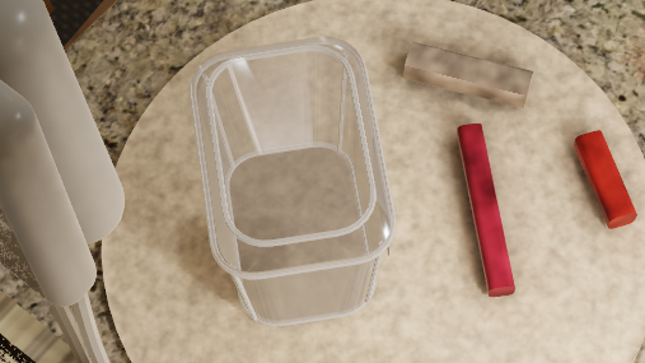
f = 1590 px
The camera depth at the clear plastic container at (279, 103) is 98.9 cm.
Measured from the camera, the short red bar at (604, 172) is 109.0 cm away.
The long crimson bar at (496, 241) appears at a camera distance of 107.1 cm.
The distance between the camera and the surface at (512, 93) comes out to 111.8 cm.
